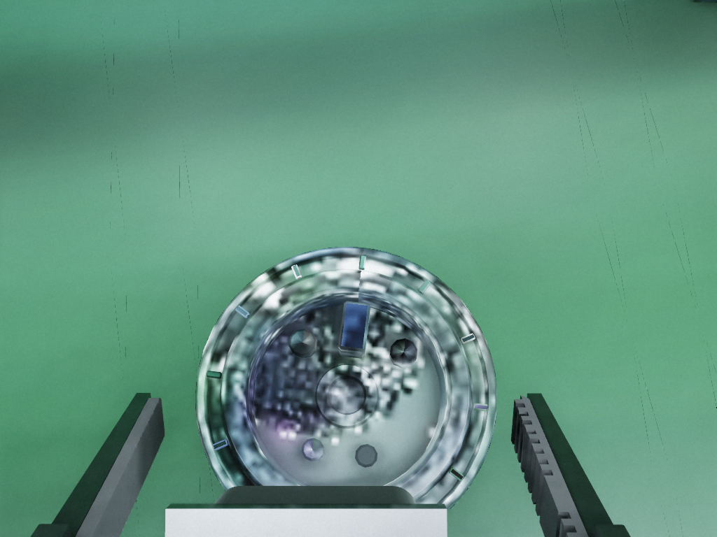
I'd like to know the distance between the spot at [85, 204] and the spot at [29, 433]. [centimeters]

8.2 cm

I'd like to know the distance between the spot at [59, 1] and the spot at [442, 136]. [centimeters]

15.9 cm

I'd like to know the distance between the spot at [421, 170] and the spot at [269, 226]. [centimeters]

5.9 cm

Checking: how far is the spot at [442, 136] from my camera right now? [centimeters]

27.7 cm

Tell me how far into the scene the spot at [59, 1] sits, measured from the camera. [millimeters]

291 mm

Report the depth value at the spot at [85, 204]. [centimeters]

26.9 cm

